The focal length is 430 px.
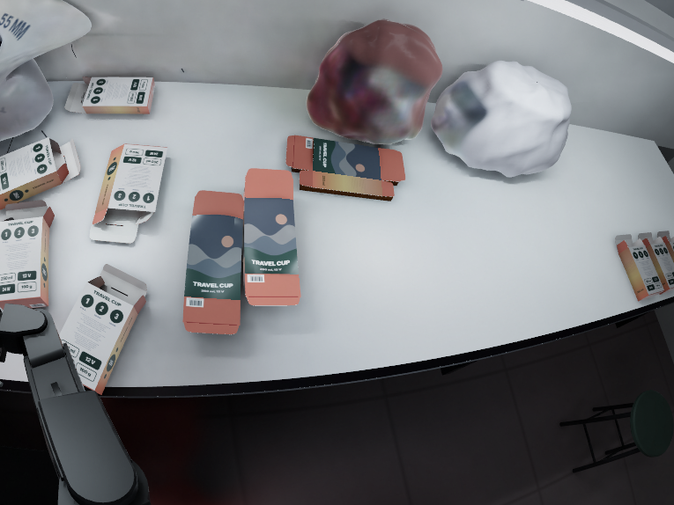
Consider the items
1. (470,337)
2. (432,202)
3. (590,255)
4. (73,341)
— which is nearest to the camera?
(73,341)

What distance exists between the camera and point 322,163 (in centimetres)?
111.4

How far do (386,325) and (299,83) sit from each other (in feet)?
2.513

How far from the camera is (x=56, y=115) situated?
984mm

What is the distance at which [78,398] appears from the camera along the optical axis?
441 millimetres

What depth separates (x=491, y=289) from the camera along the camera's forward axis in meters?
1.095

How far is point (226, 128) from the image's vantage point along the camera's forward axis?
1.116 m

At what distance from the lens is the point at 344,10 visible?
101.1 cm

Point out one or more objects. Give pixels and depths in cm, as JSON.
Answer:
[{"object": "travel cup sleeve", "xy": [262, 281], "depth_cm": 89.3}, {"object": "flat travel cup carton", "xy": [330, 171], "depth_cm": 111.1}, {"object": "white sack", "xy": [498, 98], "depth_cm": 107.5}]

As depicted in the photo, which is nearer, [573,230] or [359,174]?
[359,174]

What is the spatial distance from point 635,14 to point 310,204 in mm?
1282

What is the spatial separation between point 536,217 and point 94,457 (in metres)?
1.306

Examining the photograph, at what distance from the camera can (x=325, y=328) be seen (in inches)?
36.92

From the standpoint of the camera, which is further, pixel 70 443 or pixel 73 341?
pixel 73 341

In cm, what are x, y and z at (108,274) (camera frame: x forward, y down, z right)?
(84.4, 6.0, -49.5)

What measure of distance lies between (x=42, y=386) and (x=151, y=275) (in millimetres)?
434

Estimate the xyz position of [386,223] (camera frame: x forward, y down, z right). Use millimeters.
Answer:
(1108, -77, 128)

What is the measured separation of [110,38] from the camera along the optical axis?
0.951 meters
